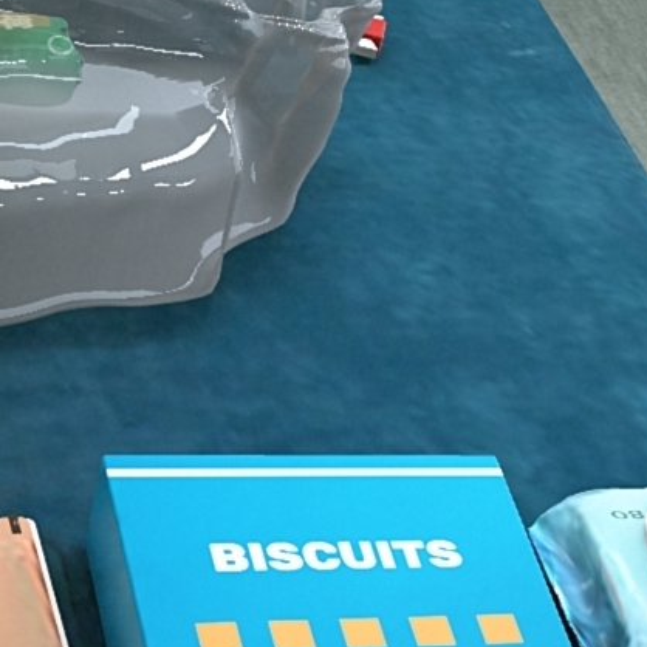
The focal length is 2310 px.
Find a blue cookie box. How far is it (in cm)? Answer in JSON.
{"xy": [359, 615], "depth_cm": 84.3}
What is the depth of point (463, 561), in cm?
88.1
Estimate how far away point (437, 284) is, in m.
1.10
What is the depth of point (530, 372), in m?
1.06
